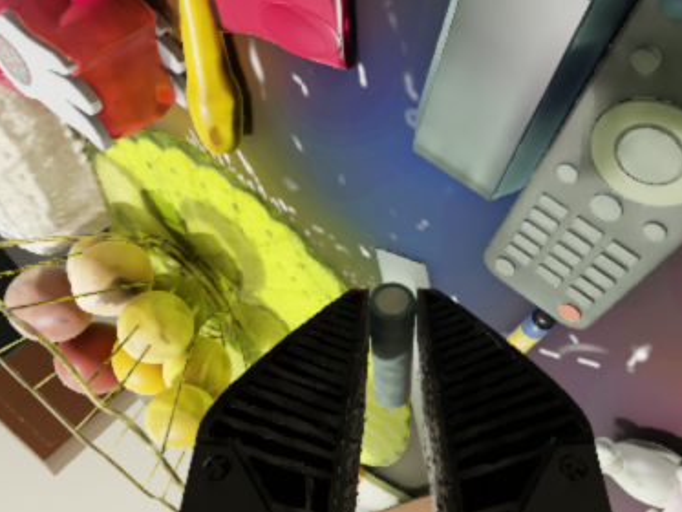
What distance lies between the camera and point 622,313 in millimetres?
231

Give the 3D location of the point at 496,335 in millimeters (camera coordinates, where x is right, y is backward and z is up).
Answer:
(32, -125, -17)

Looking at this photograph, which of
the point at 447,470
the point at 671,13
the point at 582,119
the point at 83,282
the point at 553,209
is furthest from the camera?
the point at 83,282

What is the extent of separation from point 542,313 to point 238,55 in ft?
0.583

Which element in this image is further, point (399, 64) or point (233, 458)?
point (399, 64)

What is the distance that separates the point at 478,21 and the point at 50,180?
371mm

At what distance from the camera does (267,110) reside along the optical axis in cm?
29.6

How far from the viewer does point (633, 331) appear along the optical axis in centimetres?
23.4

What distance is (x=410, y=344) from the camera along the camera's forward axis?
14.0cm

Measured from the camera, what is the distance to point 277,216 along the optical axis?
35.0 centimetres

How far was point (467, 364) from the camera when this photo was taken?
118 millimetres

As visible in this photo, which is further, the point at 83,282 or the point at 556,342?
the point at 83,282

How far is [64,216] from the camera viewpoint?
1.550 ft

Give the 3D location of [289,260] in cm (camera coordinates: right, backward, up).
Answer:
(-3.0, -37.1, -0.3)

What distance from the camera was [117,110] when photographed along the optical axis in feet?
0.992

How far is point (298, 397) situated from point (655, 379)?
0.190 m

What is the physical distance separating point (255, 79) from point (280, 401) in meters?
0.208

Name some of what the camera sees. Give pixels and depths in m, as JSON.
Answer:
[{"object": "small dark battery", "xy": [399, 361], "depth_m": 0.143}, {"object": "yellow handled screwdriver", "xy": [211, 88], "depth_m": 0.284}, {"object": "yellow fruit", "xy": [156, 324], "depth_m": 0.395}]
